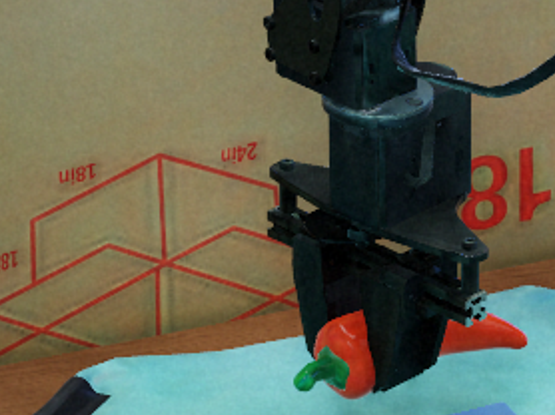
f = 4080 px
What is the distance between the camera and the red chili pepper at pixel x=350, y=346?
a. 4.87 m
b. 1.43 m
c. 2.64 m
b
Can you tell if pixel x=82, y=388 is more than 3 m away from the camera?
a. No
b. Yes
a
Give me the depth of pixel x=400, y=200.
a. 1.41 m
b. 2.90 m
a
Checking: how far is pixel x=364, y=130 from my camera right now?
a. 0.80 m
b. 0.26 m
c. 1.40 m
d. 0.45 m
c
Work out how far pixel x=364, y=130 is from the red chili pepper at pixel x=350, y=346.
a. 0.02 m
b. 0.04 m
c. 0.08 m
c
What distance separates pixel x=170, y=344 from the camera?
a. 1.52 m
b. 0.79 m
a
